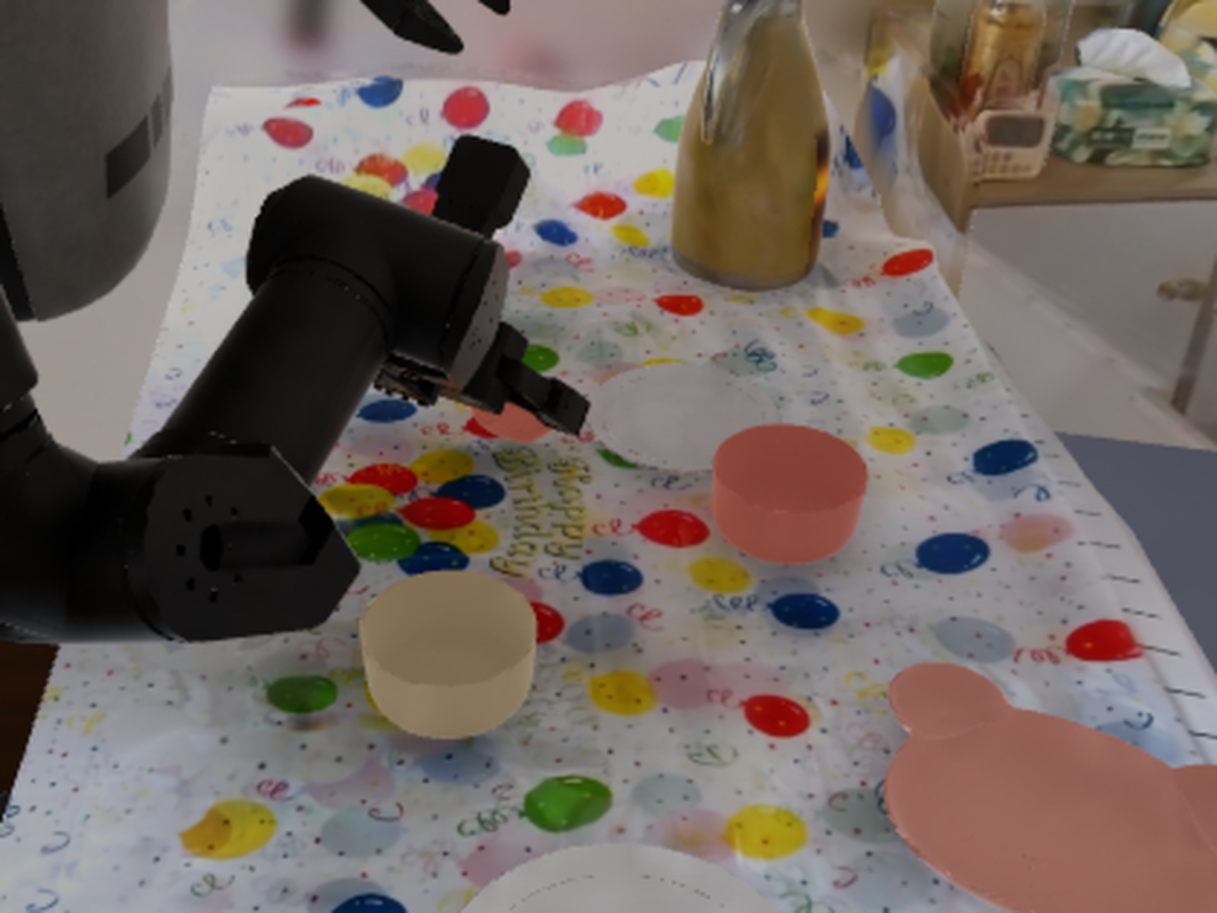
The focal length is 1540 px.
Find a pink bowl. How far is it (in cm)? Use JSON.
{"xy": [789, 479], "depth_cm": 114.0}
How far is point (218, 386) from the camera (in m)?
0.73
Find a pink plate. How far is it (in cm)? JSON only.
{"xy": [1030, 824], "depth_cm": 88.9}
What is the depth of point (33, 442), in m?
0.59
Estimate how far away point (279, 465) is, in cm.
66.8
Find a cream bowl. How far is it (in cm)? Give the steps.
Pixel: (433, 641)
Edges: (362, 655), (533, 655)
Size in the image = 533 - 362 = 171 px
Real size: about 10.1 cm
Distance from the camera = focal length * real size / size in the image = 1540 * 10.1 / 171 = 91.0 cm
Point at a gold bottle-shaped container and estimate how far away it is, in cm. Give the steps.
Pixel: (775, 123)
Edges: (687, 111), (828, 124)
Size in the image = sqrt((828 - 687)^2 + (124 - 111)^2) = 142 px
Real size: about 12.1 cm
Distance from the camera = focal length * real size / size in the image = 1540 * 12.1 / 142 = 131.2 cm
